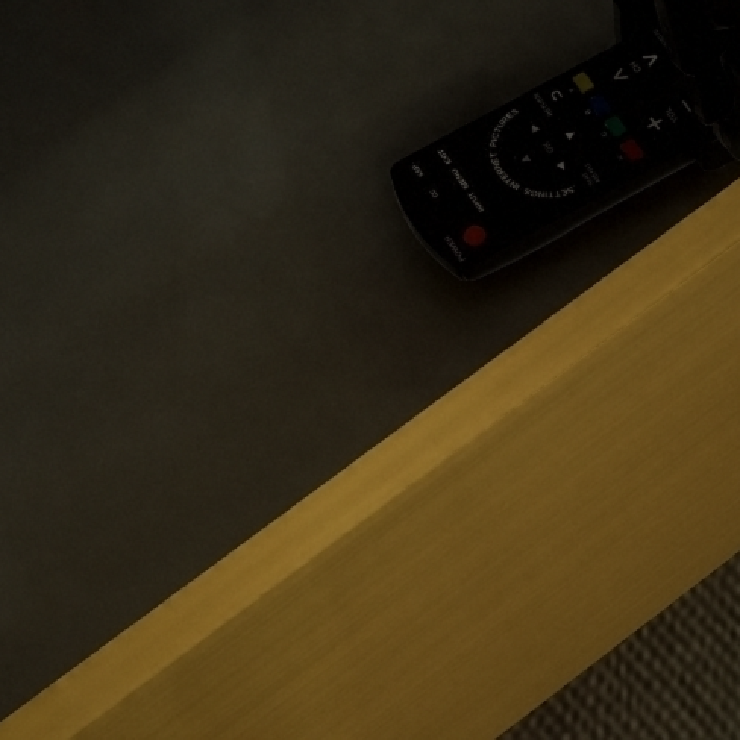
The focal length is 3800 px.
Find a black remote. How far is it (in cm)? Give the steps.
Pixel: (623, 138)
Edge pixels: (518, 96), (585, 221)
Size in pixels = √((585 − 518)² + (221 − 96)²) = 142 px
Physical size ≈ 5.1 cm
Distance from the camera = focal length × physical size / size in pixels = 3800 × 5.1 / 142 = 136.5 cm
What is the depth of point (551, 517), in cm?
116.8
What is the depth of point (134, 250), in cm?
133.4
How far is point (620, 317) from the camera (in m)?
1.110
